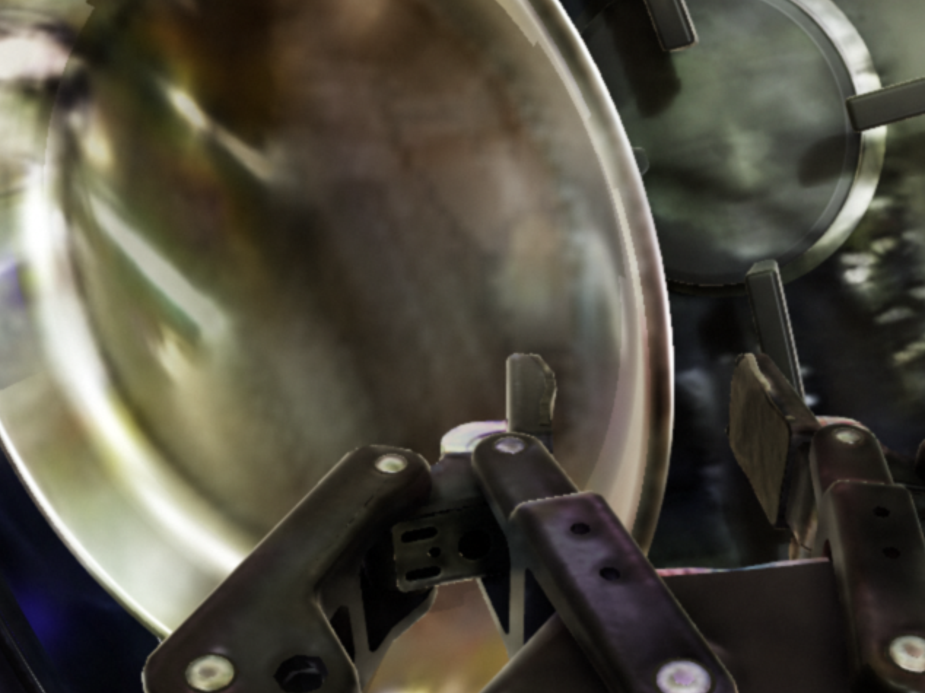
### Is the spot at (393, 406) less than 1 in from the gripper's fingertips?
Nope.

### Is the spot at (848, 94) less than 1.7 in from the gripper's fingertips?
Nope.

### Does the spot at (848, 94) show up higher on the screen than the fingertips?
Yep.

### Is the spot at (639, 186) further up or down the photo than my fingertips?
Up.

